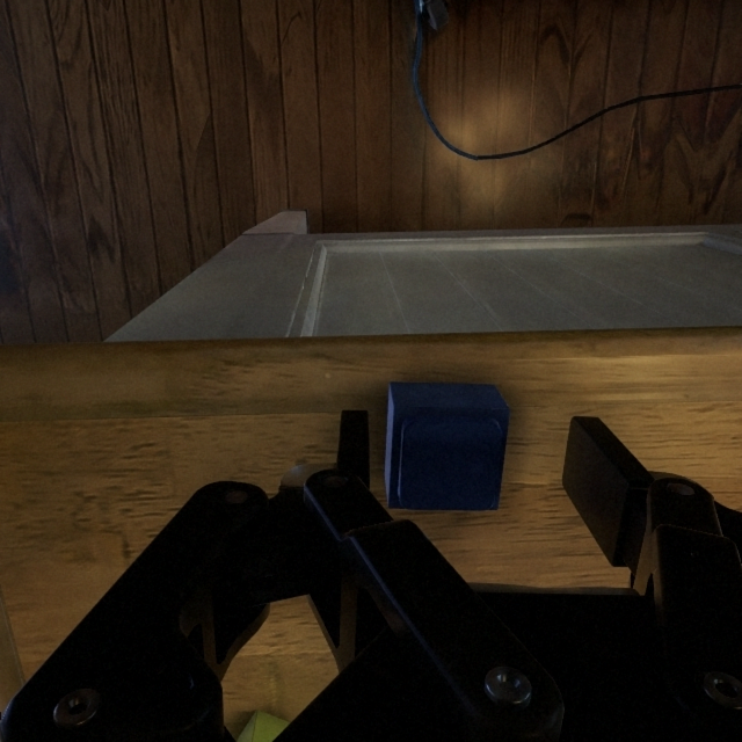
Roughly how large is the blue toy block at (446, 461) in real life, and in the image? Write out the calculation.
True span ≈ 3.6 cm
Edges: (445, 509), (448, 383)
Span in pixels = √((448 − 445)² + (509 − 383)²) = 126 px
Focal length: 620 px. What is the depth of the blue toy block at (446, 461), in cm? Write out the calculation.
Depth = focal length × true span ÷ span in pixels = 620 × 3.6 ÷ 126 = 17.7 cm
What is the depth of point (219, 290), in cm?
39.2
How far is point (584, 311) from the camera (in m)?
0.38
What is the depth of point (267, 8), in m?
0.95
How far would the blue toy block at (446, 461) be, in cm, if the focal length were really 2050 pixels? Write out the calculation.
Depth = focal length × true span ÷ span in pixels = 2050 × 3.6 ÷ 126 = 58.6 cm
